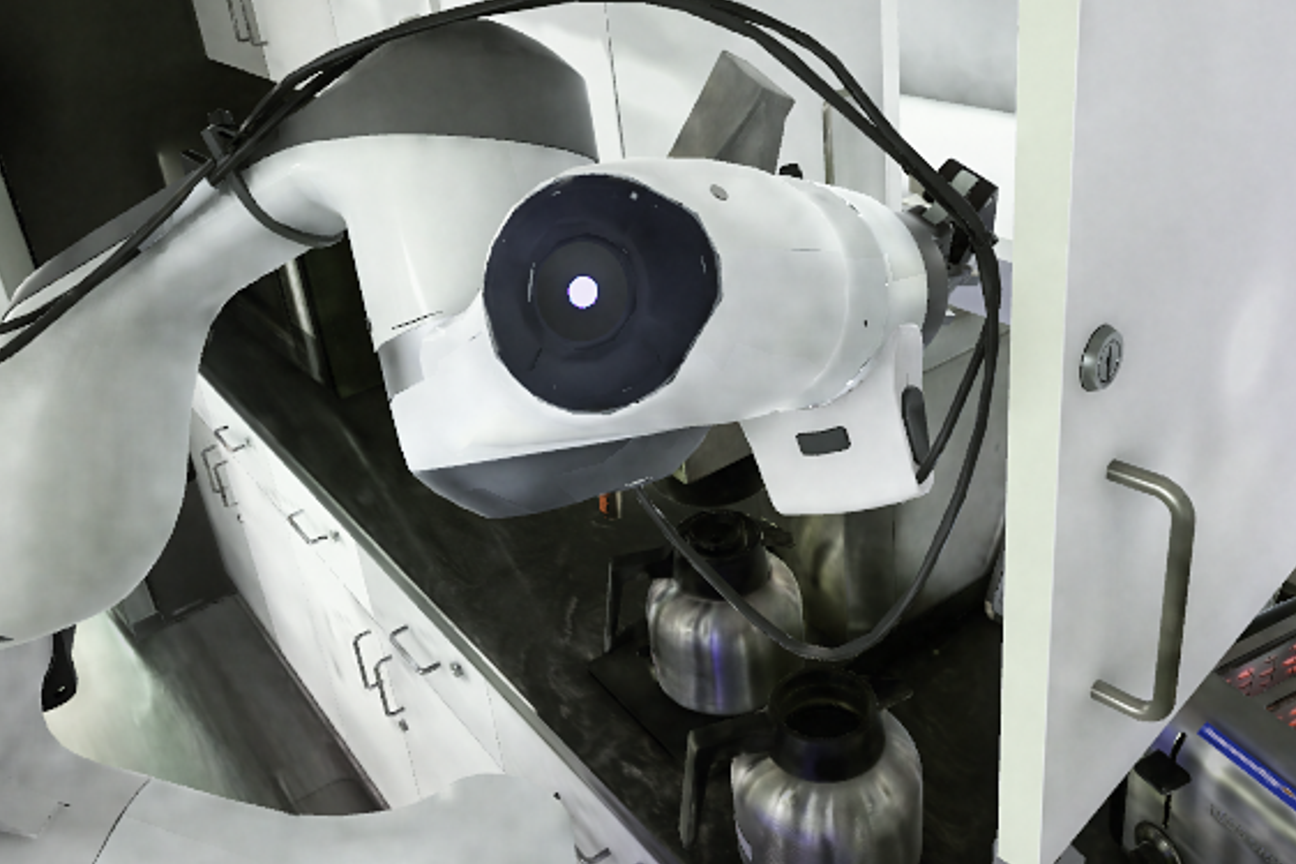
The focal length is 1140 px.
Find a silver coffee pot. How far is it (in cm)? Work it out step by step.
Pixel: (810, 828)
Endpoints: (684, 778), (921, 778)
Size in pixels = 921 − 684 = 237 px
Real size ≈ 19.9 cm
Distance = focal length × real size ÷ size in pixels = 1140 × 19.9 ÷ 237 = 95.7 cm
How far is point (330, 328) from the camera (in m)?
1.874
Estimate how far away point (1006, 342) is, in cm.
117.3
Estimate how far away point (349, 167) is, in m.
0.405
